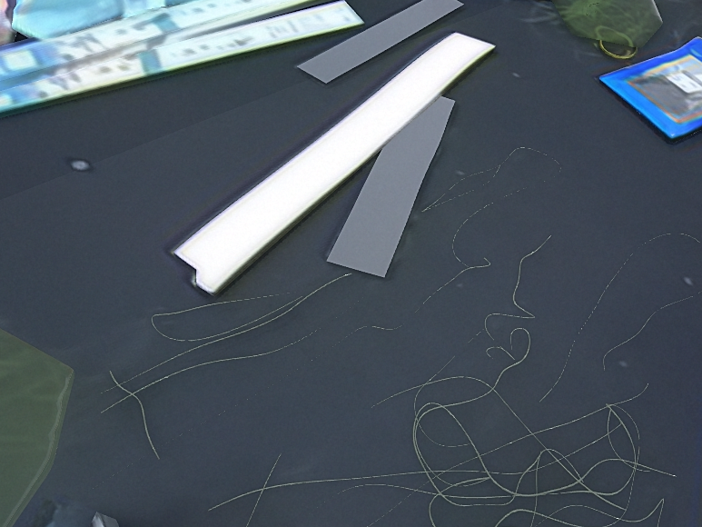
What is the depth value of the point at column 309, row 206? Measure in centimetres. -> 37.1 cm
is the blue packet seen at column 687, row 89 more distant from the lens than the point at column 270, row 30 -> no
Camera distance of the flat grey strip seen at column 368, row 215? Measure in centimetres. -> 36.4 cm
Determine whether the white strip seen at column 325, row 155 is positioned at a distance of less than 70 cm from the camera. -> yes
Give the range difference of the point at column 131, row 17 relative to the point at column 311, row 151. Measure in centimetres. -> 13.0 cm
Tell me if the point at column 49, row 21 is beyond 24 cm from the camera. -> yes
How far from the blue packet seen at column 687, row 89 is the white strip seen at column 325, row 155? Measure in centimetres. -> 33.4 cm
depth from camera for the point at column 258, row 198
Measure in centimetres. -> 38.4 cm
